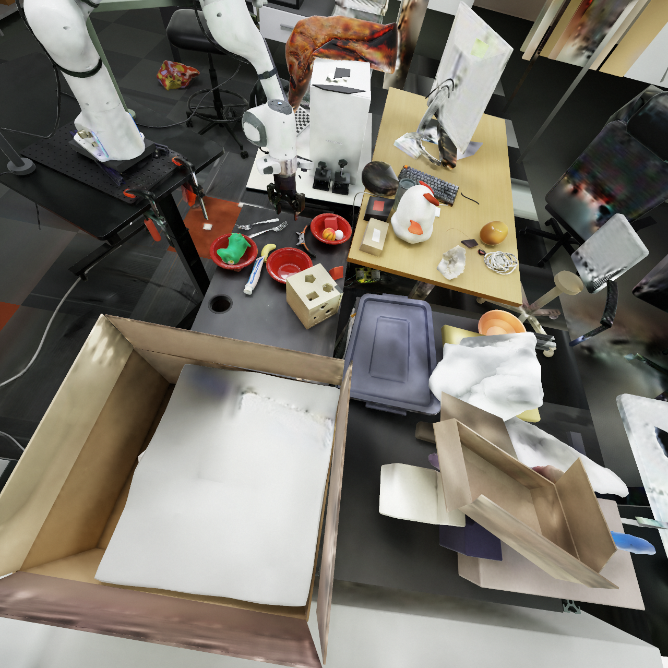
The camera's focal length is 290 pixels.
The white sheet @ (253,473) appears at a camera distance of 2.0 feet.
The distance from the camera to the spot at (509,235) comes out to 4.7 feet.
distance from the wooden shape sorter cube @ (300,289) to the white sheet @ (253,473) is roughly 1.9 feet
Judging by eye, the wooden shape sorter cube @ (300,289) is 3.2 feet from the camera.
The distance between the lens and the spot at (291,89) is 4.7 feet.
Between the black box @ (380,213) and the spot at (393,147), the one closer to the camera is the black box @ (380,213).
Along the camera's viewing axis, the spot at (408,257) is 4.2 feet out.
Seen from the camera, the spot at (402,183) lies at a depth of 4.3 feet.
